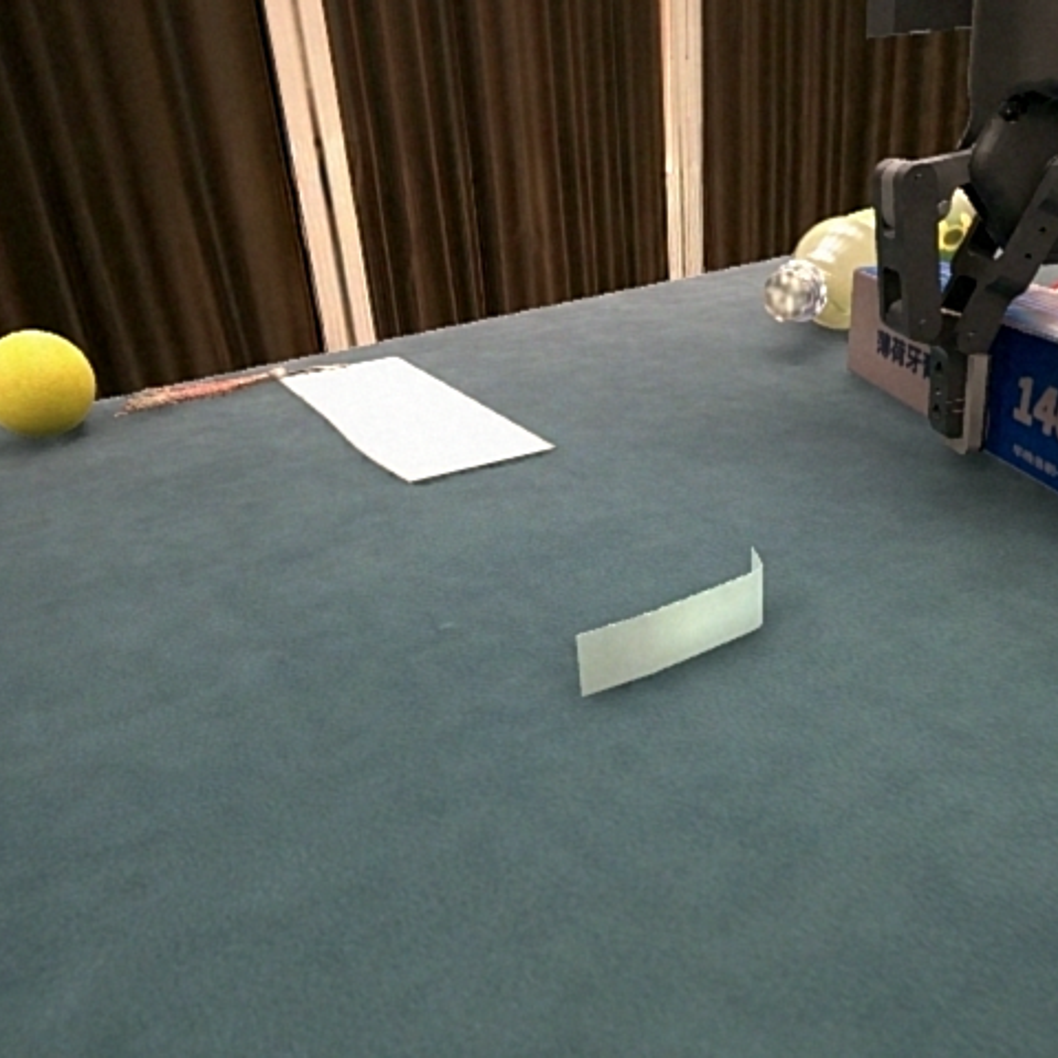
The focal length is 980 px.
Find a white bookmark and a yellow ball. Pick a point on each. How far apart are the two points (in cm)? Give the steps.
White bookmark: at (378, 422), depth ≈ 47.2 cm
Yellow ball: at (49, 393), depth ≈ 47.8 cm
Difference across the image ≈ 16.1 cm
Depth difference = 47.8 - 47.2 = 0.6 cm
Straight-line distance = sqrt(difference across the image^2 + depth difference^2) = sqrt(16.1^2 + 0.6^2) = 16.1 cm
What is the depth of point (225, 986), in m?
0.17
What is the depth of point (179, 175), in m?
0.94
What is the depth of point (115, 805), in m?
0.22
